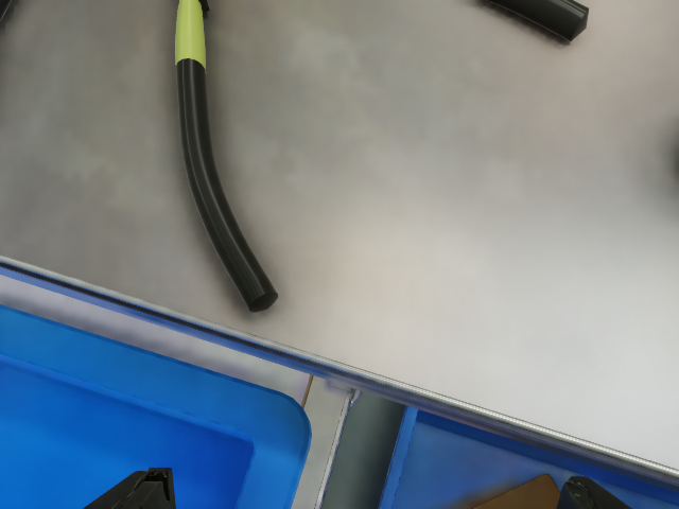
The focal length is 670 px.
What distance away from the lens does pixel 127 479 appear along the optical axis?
91 millimetres

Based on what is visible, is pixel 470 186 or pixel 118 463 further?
pixel 118 463

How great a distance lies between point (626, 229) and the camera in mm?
184

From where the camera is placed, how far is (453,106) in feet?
0.651

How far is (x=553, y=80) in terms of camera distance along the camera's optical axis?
0.200 meters

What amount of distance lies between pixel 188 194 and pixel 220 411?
7.8 centimetres

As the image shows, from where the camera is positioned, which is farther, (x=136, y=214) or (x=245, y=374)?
(x=245, y=374)

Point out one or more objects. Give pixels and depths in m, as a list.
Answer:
- pliers (194, 95): 0.188 m

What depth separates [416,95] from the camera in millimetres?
200

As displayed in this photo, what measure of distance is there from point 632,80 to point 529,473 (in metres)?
0.828

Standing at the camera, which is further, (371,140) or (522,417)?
(371,140)

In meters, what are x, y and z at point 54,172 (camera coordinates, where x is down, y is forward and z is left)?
(-0.024, 0.195, 0.083)

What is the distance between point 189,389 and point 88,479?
3.95 inches

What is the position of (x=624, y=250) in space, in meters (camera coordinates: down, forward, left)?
(-0.001, 0.182, -0.077)

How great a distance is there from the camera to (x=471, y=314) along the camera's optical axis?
178mm

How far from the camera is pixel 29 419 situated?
0.301 metres

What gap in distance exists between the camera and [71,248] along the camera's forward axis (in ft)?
0.614

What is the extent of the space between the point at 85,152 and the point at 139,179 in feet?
0.063
